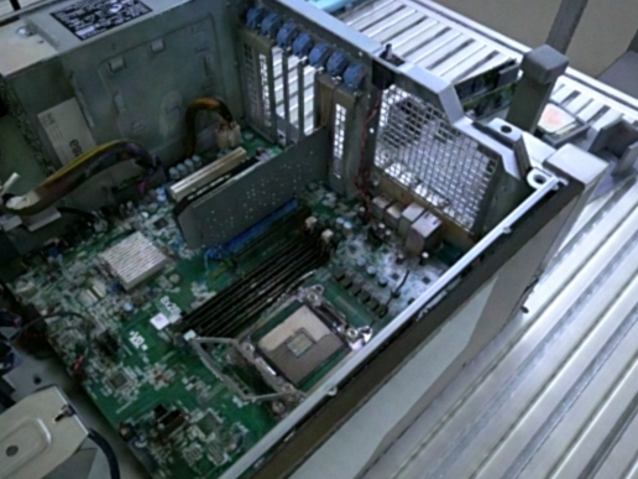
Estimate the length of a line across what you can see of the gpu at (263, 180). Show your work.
Actual size ≈ 16.8 cm
Edge pixels: (188, 247), (330, 122)
Apparent size = sqrt((330 - 188)^2 + (247 - 122)^2) = 189 px
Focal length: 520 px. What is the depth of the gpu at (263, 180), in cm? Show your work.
Distance = focal length * actual size / apparent size = 520 * 16.8 / 189 = 46.2 cm
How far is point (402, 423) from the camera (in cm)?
37.3
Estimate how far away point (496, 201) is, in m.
0.383
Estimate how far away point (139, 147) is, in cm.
44.4
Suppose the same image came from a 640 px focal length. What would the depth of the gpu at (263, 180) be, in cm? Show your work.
Distance = focal length * actual size / apparent size = 640 * 16.8 / 189 = 56.9 cm
